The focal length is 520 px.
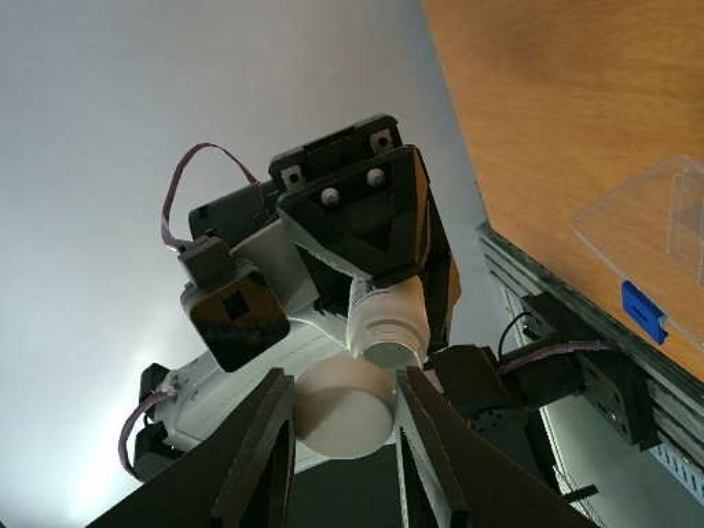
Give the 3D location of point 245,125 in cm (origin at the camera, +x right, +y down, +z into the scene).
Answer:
(-14.9, -19.3, 72.3)

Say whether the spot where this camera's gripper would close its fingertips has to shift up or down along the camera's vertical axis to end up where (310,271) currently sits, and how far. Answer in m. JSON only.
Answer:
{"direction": "up", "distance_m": 0.027}

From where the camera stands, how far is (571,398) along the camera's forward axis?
2.333 feet

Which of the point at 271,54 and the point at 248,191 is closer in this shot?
the point at 248,191

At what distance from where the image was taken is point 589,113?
36.1 centimetres

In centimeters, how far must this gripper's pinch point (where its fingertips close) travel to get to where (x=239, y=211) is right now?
21.5

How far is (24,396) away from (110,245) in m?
0.30

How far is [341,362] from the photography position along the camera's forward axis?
0.12 meters

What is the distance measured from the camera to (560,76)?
0.38 metres

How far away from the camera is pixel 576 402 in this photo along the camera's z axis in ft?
2.28

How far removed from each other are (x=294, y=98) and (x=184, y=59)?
0.15 metres

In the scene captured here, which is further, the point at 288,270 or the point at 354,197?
the point at 288,270

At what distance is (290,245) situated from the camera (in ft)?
0.86

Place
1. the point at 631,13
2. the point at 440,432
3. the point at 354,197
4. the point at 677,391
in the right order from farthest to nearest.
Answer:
the point at 677,391
the point at 631,13
the point at 354,197
the point at 440,432

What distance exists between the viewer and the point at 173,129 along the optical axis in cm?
71.3

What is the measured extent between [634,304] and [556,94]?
0.23 metres

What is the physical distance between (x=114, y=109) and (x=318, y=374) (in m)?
0.70

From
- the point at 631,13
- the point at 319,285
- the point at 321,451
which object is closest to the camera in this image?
the point at 321,451

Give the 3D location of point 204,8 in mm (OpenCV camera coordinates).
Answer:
(-191, -329, 667)

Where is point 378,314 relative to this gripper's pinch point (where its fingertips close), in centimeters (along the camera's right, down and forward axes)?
(1.0, -1.5, 3.7)

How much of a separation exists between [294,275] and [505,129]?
348 millimetres

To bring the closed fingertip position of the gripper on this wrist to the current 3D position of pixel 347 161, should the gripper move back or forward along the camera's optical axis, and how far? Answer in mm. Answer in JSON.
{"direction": "forward", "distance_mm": 111}

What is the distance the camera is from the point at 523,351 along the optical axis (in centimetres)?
52.9

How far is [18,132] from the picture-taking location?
2.261 feet

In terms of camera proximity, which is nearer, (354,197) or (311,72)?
(354,197)

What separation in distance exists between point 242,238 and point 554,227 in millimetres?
327

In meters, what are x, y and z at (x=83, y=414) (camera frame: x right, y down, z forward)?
(-0.441, 0.247, 0.848)
